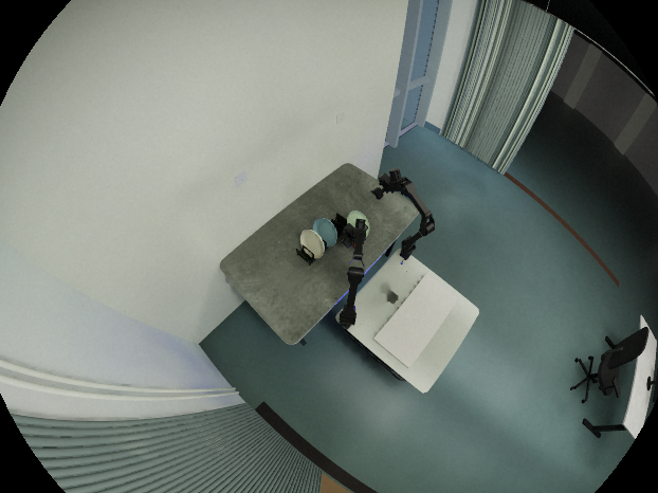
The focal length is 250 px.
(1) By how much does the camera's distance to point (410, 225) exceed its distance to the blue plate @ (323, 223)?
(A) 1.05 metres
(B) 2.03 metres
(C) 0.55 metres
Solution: (A) 1.05 metres
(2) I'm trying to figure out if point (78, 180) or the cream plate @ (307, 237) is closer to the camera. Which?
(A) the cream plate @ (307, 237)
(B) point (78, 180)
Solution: (B) point (78, 180)
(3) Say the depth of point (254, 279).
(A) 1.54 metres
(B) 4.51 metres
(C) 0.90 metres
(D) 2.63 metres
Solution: (A) 1.54 metres
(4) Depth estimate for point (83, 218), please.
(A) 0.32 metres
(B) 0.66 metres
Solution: (B) 0.66 metres
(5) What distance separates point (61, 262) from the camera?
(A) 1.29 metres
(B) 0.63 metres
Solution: (B) 0.63 metres
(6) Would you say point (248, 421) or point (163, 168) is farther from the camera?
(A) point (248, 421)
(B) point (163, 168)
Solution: (A) point (248, 421)
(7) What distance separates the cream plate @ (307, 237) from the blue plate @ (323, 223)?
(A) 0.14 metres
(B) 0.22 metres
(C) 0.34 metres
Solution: (A) 0.14 metres
